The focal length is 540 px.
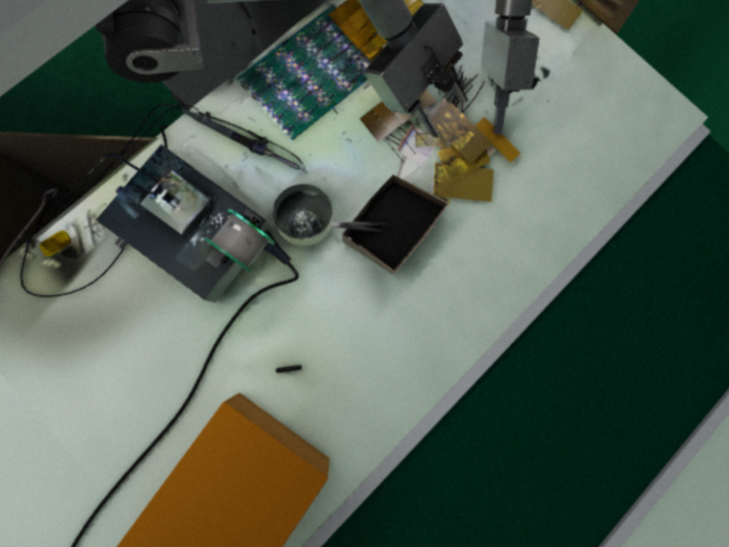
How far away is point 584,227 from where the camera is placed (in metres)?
0.88

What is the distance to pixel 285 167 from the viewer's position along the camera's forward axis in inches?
34.41

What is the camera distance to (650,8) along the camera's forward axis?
1.79 meters

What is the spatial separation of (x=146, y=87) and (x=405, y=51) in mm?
1235

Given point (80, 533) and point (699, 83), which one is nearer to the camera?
point (80, 533)

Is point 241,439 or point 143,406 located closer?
point 241,439

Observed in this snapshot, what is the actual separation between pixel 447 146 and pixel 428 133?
0.04 metres

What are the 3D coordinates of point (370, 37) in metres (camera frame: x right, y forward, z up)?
(0.011, 0.889, 0.401)

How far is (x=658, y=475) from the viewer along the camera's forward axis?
0.85 m

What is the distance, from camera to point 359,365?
0.85 metres

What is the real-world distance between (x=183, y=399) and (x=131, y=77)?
1.541ft

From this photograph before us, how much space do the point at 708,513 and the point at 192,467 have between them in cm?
76.5

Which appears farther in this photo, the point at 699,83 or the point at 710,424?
the point at 699,83

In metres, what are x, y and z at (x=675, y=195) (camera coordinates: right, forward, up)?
(0.533, 0.902, 0.136)

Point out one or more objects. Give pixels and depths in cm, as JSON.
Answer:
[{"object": "orange carton", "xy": [252, 503], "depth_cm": 71.6}, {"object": "cardboard box", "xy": [390, 246], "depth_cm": 83.5}, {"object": "green circuit board", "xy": [304, 103], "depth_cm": 88.2}, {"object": "yellow strip", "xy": [445, 124], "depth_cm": 87.6}]

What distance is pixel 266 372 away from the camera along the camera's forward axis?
841mm

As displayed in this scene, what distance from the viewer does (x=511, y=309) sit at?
0.86 metres

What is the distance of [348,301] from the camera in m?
0.86
